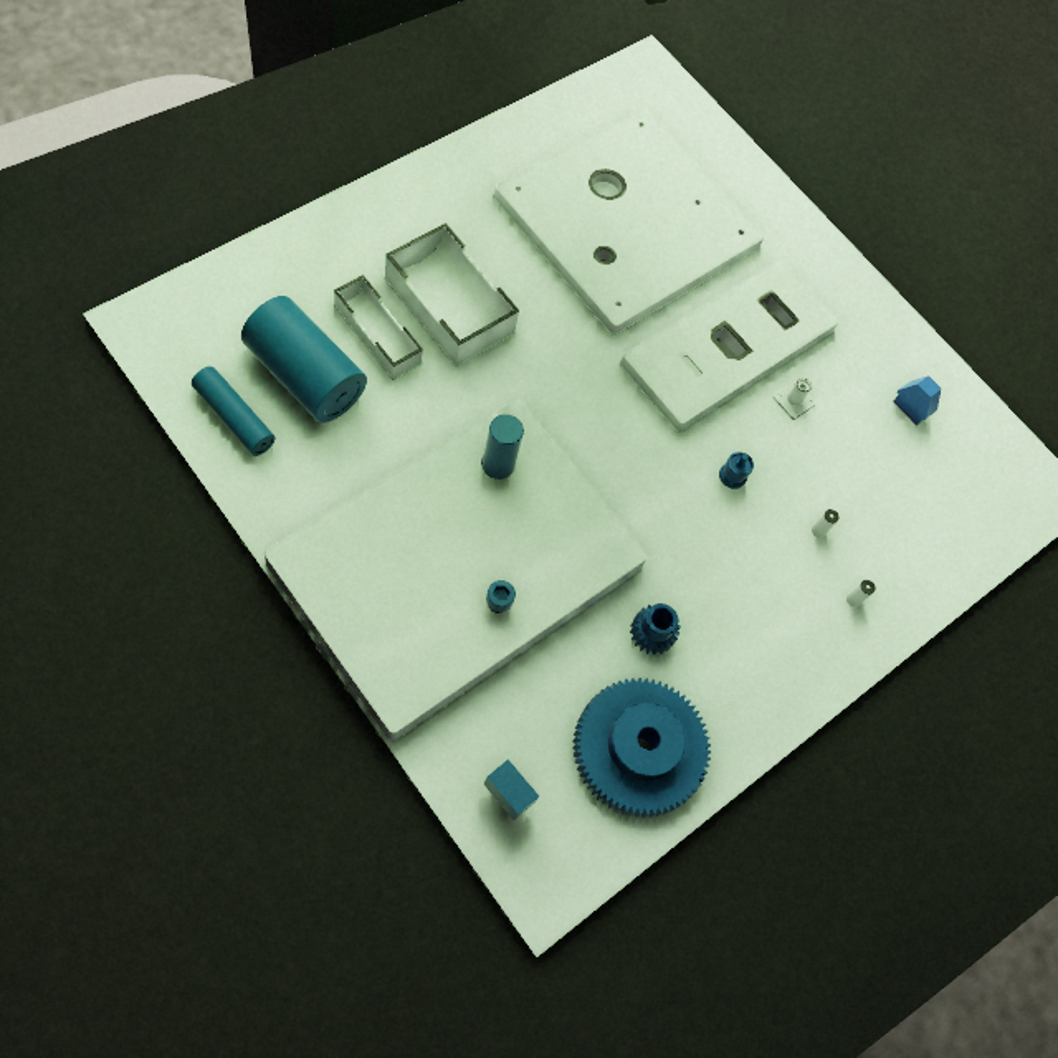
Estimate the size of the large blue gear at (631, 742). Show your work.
True size ≈ 6.2 cm
Edges: (580, 717), (704, 779)
Size in the image = √((704 − 580)² + (779 − 717)²) = 139 px
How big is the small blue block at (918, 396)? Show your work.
True size ≈ 2.2 cm
Edges: (906, 384), (934, 413)
Size in the image = √((934 − 906)² + (413 − 384)²) = 40 px
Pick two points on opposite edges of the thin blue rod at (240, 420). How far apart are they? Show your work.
True size ≈ 5.2 cm
Edges: (198, 371), (267, 450)
Size in the image = √((267 − 198)² + (450 − 371)²) = 105 px
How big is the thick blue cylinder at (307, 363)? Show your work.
True size ≈ 6.6 cm
Edges: (256, 309), (350, 407)
Size in the image = √((350 − 256)² + (407 − 309)²) = 136 px
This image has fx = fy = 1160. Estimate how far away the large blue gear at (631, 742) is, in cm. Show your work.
Distance = focal length × true size / size in the image = 1160 × 6.2 / 139 = 51.7 cm
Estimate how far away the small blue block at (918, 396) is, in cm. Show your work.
Distance = focal length × true size / size in the image = 1160 × 2.2 / 40 = 63.8 cm
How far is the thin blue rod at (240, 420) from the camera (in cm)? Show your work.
Distance = focal length × true size / size in the image = 1160 × 5.2 / 105 = 57.4 cm
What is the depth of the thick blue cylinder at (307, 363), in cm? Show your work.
Distance = focal length × true size / size in the image = 1160 × 6.6 / 136 = 56.3 cm
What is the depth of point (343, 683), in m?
0.530
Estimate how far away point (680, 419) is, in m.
0.598
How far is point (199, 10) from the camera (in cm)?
179.9
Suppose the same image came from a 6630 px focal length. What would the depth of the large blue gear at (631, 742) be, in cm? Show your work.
Distance = focal length × true size / size in the image = 6630 × 6.2 / 139 = 295.7 cm
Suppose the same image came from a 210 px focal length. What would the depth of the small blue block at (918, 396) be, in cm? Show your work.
Distance = focal length × true size / size in the image = 210 × 2.2 / 40 = 11.6 cm
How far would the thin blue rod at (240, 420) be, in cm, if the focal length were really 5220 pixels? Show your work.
Distance = focal length × true size / size in the image = 5220 × 5.2 / 105 = 258.5 cm
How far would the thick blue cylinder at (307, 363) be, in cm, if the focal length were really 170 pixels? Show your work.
Distance = focal length × true size / size in the image = 170 × 6.6 / 136 = 8.2 cm
